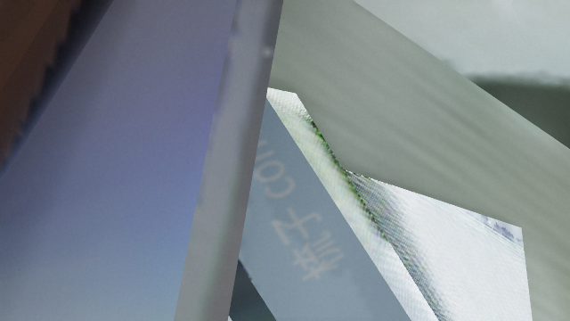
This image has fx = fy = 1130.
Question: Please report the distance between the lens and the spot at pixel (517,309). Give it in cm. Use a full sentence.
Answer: The picture puts the spot at pixel (517,309) at a depth of 32.7 cm.

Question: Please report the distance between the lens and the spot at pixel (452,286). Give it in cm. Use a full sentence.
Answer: The picture puts the spot at pixel (452,286) at a depth of 30.9 cm.

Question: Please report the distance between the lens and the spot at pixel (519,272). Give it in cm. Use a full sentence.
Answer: The picture puts the spot at pixel (519,272) at a depth of 33.2 cm.

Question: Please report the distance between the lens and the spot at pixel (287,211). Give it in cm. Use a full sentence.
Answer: The picture puts the spot at pixel (287,211) at a depth of 23.9 cm.

